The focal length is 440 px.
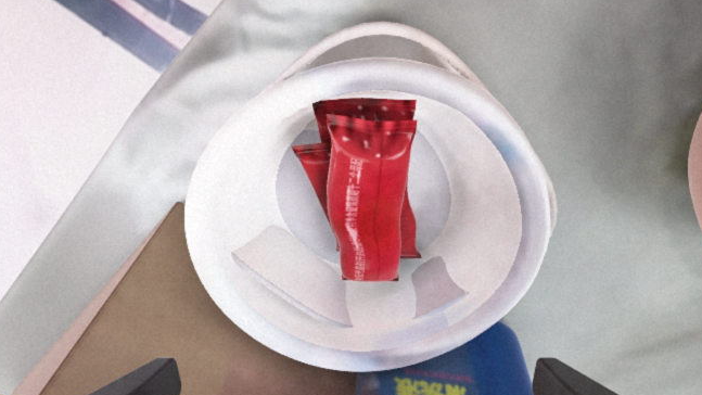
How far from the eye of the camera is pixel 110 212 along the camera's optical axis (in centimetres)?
31.6

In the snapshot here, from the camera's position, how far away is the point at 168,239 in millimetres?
279

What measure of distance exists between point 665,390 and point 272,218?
409 mm

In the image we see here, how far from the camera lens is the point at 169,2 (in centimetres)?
72.3

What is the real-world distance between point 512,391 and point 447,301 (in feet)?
0.30

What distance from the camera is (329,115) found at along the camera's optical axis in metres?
0.19

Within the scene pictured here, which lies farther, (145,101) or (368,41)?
(145,101)

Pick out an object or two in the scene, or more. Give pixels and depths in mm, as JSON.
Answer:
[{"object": "long red snack bar", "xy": [356, 226], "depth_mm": 236}, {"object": "white basin", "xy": [314, 285], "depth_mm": 293}]

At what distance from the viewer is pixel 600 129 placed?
0.883ft

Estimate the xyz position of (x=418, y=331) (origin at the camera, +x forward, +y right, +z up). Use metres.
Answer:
(0.271, 0.042, -0.084)

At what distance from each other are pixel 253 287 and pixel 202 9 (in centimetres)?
60.9

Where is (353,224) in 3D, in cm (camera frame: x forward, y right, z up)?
(23.5, 0.1, -1.4)

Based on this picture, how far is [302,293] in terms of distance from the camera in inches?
11.06

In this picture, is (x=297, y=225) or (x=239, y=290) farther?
(x=297, y=225)

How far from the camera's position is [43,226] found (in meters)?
0.97

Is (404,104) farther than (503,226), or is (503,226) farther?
(503,226)

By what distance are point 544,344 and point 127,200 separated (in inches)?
13.96

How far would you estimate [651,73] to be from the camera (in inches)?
9.86
